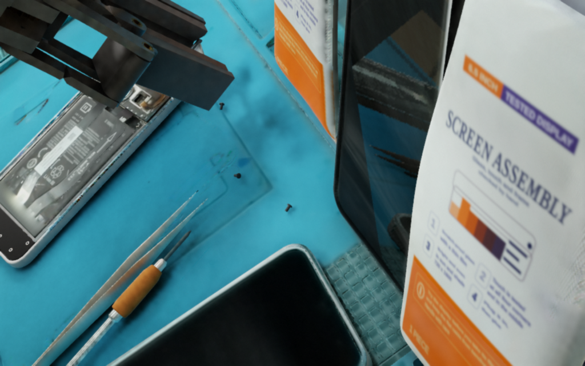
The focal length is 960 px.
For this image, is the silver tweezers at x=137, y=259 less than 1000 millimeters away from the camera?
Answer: yes
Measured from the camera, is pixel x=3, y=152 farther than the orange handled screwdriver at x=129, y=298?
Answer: yes
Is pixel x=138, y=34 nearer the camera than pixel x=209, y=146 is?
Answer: yes
